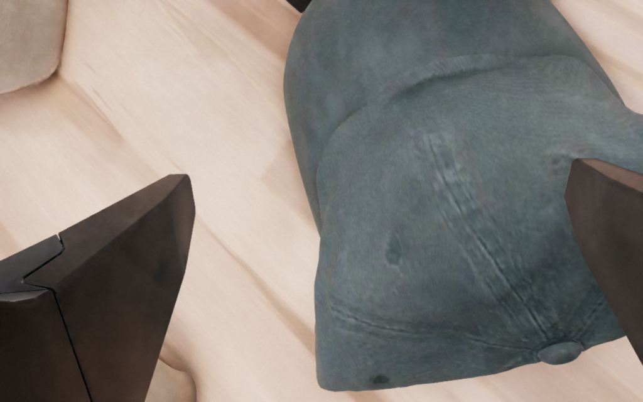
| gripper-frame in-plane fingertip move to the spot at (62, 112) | left: 20.8 cm and down: 8.3 cm |
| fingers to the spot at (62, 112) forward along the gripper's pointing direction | 27.1 cm |
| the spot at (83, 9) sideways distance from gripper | left: 19.1 cm |
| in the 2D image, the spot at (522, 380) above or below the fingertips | below |
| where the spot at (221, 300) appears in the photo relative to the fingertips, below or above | below |
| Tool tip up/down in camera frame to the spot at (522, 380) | down |
